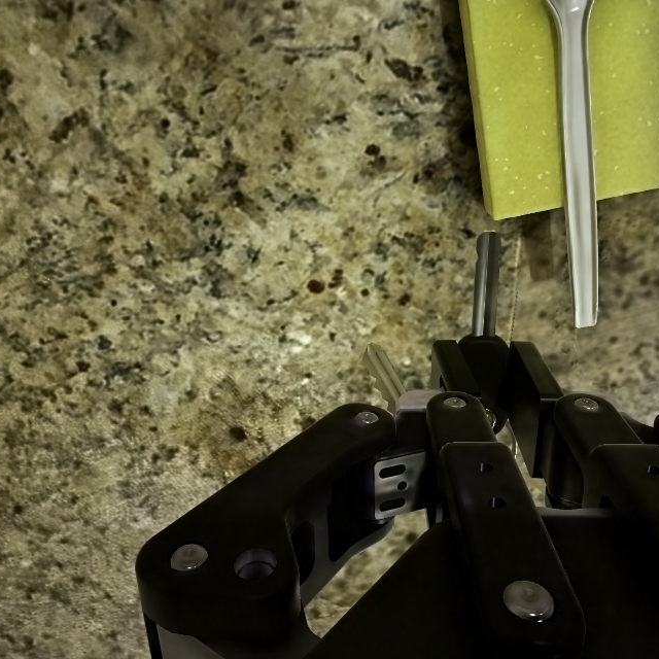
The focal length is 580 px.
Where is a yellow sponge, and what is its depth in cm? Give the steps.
Location: (506, 142)
Edges: (472, 110), (559, 99)
Size in pixels = sqrt((559 - 472)^2 + (110 - 99)^2) = 88 px
Actual size: about 3.1 cm
Depth = focal length * actual size / size in pixels = 580 * 3.1 / 88 = 20.4 cm
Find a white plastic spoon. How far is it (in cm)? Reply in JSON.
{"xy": [579, 216], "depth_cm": 21.9}
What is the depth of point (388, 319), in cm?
26.3
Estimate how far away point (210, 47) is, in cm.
22.8
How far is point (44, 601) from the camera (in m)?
0.34
